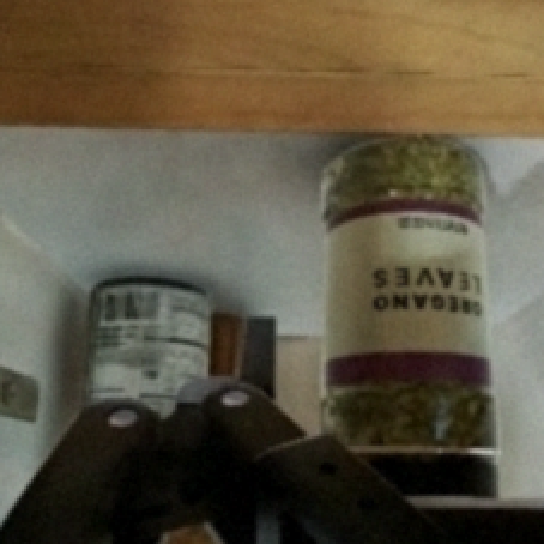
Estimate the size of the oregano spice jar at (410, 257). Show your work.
Real size ≈ 8.0 cm
Edge pixels: (410, 136), (410, 461)
Size in pixels = 461 − 136 = 325 px
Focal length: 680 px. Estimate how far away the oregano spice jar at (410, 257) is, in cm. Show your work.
Distance = focal length × real size / size in pixels = 680 × 8.0 / 325 = 16.7 cm
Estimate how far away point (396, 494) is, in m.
0.089
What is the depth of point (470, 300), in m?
0.169
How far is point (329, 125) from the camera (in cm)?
17.7
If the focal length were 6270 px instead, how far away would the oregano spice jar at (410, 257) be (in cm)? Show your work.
Distance = focal length × real size / size in pixels = 6270 × 8.0 / 325 = 154.3 cm
